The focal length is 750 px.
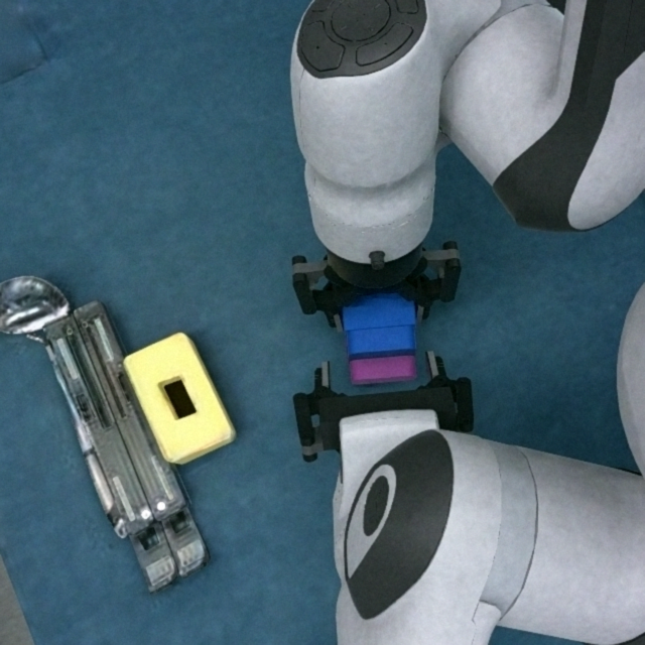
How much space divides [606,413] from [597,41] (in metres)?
0.439

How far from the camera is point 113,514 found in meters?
0.696

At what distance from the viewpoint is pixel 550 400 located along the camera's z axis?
0.701m

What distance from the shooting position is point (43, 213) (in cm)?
78.3

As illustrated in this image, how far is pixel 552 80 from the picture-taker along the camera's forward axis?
39.8cm

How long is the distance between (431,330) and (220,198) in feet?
0.841

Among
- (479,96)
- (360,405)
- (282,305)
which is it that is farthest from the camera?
(282,305)

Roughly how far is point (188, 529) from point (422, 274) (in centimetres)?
31.7

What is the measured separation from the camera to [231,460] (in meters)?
0.709

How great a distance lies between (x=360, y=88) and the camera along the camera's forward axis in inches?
15.22

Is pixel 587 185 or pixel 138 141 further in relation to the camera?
pixel 138 141

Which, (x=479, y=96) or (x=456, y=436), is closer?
(x=456, y=436)

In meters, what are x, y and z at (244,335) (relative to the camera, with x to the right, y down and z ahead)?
(-0.077, 0.012, 0.737)

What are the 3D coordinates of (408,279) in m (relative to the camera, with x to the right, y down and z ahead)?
(0.071, -0.035, 0.612)

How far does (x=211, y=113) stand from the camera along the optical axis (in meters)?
0.796

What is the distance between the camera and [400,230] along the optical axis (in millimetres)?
496

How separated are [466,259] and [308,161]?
1.054ft

